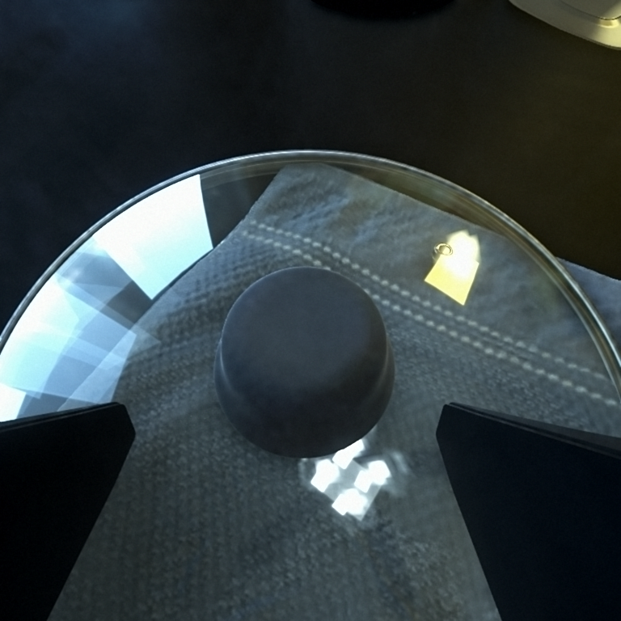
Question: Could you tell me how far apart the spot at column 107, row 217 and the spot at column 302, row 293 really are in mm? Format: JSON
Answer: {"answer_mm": 133}

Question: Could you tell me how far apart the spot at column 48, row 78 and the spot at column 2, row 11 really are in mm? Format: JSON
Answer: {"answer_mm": 106}

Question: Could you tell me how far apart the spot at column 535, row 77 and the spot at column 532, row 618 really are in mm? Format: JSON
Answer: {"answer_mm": 329}

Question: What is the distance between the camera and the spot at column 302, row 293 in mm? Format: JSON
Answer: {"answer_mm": 121}

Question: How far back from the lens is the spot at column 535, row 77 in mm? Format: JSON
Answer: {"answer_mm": 277}

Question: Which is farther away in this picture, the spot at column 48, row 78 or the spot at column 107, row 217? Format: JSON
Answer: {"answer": "spot at column 48, row 78"}

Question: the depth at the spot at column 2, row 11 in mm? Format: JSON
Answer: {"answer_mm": 312}

